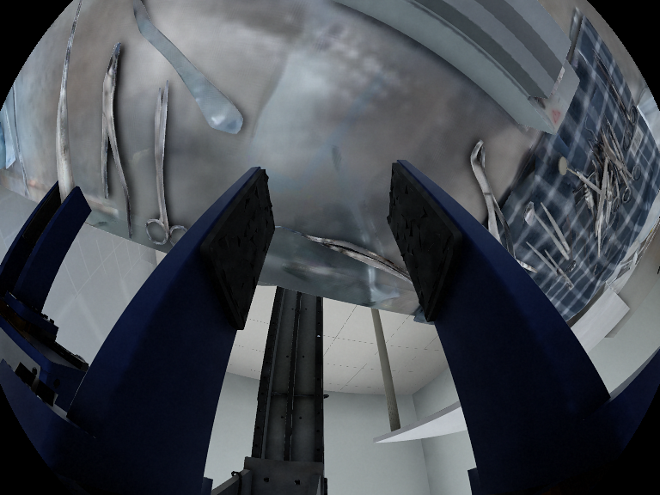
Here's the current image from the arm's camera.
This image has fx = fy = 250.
Is the metal surgical instrument @ (106, 102) or is the surface at (326, 346) the farther one from the camera?

the surface at (326, 346)

Which is further off, the surface at (296, 474) or the pale blue-grey strip @ (223, 113)?

the surface at (296, 474)

I need to know: is the slender metal instrument @ (159, 130) over 0.1 meters from the camera?

yes

Which one's further back, the surface at (450, 35) or the surface at (296, 386)?

the surface at (296, 386)

Taking 0.052 meters as the threshold, is the surface at (353, 13) beyond it from the camera?

yes

How far off is the surface at (174, 164) from whoever took this picture?

0.173 meters

Is the surface at (143, 126) less than 0.29 meters away from where the picture was taken?

yes

